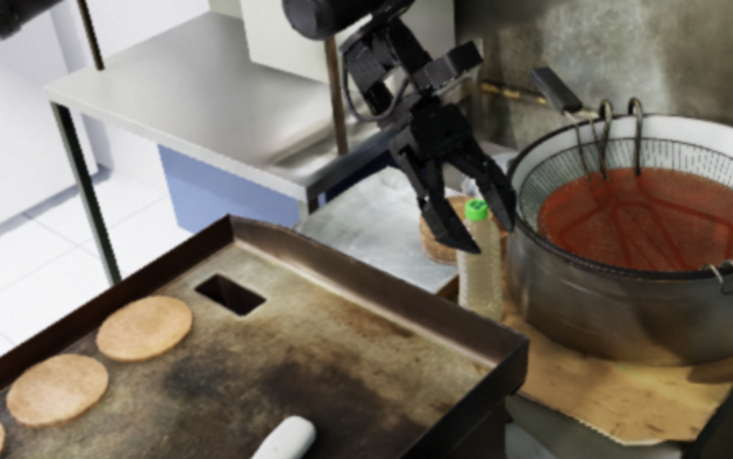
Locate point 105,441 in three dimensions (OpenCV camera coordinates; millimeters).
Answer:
(-283, 231, 992)

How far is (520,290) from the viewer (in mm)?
1329

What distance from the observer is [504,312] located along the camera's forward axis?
135.2 centimetres

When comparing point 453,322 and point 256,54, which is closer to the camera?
point 453,322

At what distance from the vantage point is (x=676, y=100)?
5.907ft

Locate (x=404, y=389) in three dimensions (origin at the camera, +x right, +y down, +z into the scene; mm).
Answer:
(42, 178, 1017)

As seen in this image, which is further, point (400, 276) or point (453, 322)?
point (400, 276)

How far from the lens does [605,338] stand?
1.228m

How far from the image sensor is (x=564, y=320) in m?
1.257

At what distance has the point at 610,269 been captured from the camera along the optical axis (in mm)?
1159

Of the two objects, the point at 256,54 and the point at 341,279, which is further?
the point at 256,54

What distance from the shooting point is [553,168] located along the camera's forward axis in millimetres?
1444

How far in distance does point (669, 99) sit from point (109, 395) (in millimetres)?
1249

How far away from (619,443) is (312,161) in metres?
0.883

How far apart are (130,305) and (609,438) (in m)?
0.628

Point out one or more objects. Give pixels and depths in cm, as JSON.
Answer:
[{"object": "large round metal pot", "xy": [645, 309], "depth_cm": 118.2}, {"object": "brown cardboard sheet", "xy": [563, 384], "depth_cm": 121.8}, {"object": "wire fry basket", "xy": [553, 94], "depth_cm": 151.4}]

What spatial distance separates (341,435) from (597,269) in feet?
1.351

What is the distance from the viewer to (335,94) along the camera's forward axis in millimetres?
1731
